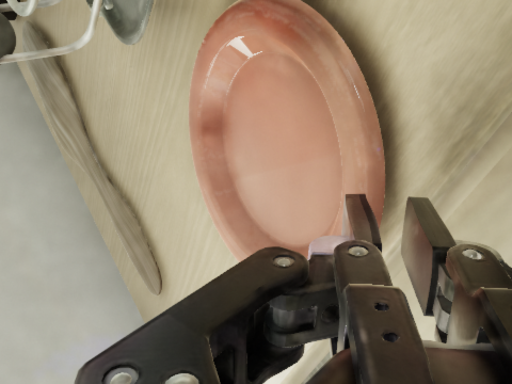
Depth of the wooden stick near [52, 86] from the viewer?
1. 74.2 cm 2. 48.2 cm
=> 2. 48.2 cm
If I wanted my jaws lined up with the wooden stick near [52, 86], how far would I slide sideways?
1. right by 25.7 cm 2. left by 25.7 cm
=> 2. left by 25.7 cm
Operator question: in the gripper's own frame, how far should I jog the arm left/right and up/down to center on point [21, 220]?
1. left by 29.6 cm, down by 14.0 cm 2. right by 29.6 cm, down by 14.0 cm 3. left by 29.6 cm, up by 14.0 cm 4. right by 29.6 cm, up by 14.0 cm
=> 1. left by 29.6 cm, down by 14.0 cm
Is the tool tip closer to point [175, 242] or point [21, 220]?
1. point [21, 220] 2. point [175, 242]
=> 2. point [175, 242]
